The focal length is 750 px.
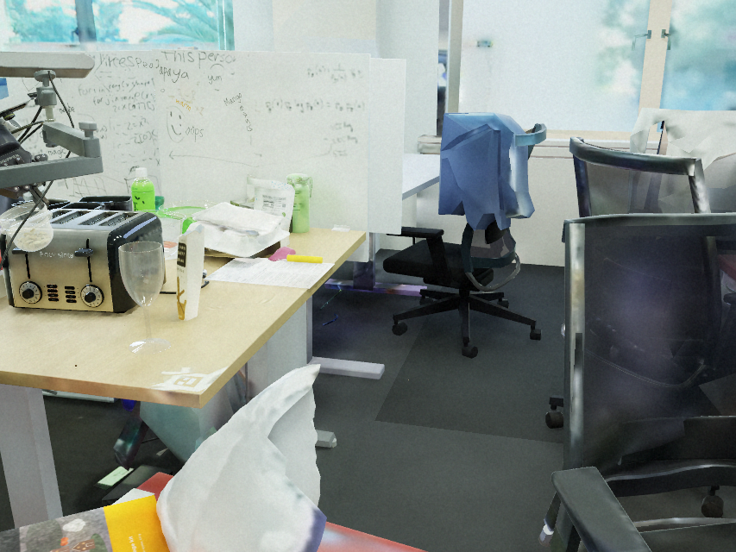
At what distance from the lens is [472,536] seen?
210.2cm

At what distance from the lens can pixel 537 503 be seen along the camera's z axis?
7.388 ft

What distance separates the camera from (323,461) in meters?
2.478

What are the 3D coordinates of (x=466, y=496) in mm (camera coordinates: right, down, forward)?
(300, 672, 2287)

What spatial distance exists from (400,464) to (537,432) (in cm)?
53.4

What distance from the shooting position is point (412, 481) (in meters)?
2.362

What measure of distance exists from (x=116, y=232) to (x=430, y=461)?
4.377ft

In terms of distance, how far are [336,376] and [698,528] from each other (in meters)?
1.788

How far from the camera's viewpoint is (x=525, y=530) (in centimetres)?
212.6

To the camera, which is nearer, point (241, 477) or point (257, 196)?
point (241, 477)

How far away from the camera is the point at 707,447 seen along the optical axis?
4.962 feet

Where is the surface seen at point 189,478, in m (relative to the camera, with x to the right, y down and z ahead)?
(-0.260, 0.295, 1.105)

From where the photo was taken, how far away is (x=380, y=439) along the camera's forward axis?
8.561 ft

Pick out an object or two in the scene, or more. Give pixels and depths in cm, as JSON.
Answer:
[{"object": "tall snack carton", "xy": [188, 310], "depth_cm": 162.1}, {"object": "clear wine glass", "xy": [143, 285], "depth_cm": 141.7}, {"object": "light green canister", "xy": [304, 191], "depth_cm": 231.3}, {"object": "white plastic bag", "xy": [242, 481], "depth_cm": 103.6}, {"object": "printed paper", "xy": [257, 266], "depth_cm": 200.8}]

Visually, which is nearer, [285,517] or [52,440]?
[285,517]

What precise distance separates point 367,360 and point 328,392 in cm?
34.0

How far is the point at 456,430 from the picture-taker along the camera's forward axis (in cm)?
266.6

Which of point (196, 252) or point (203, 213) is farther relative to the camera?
point (203, 213)
